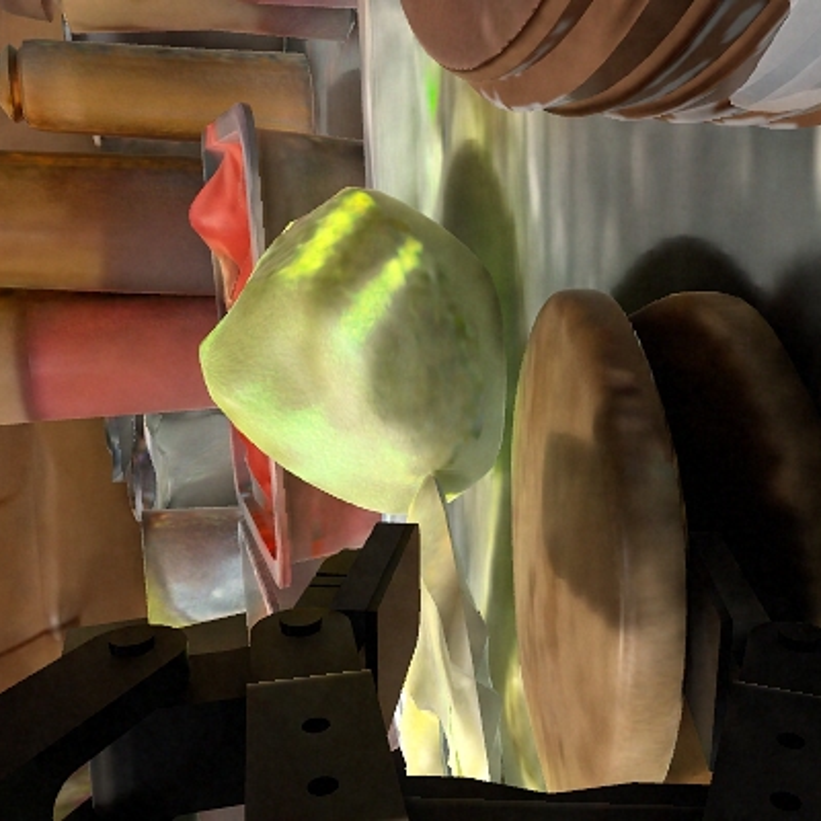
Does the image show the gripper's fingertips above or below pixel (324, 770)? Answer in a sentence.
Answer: In the image, the gripper's fingertips are above pixel (324, 770).
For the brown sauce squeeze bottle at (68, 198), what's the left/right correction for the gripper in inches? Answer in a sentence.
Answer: Taken left-right from the claw, the brown sauce squeeze bottle at (68, 198) is located 9.9 inches to the left.
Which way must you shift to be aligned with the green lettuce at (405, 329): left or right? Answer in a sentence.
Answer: In the photo, the green lettuce at (405, 329) is found to the left of the gripper.
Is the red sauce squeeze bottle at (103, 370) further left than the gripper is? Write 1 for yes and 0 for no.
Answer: 1
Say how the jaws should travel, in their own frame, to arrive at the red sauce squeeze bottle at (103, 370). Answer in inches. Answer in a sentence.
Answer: In the end effector's own frame, reaching the red sauce squeeze bottle at (103, 370) takes a move of 9.7 inches to the left, 1.1 inches down and 14.0 inches forward.
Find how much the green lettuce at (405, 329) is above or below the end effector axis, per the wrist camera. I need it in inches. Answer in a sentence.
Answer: In the tool frame, the up-or-down offset from the tool line to the green lettuce at (405, 329) is 1.2 inches up.
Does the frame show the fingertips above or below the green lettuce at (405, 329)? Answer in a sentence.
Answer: The fingertips appear below the green lettuce at (405, 329) in the frame.
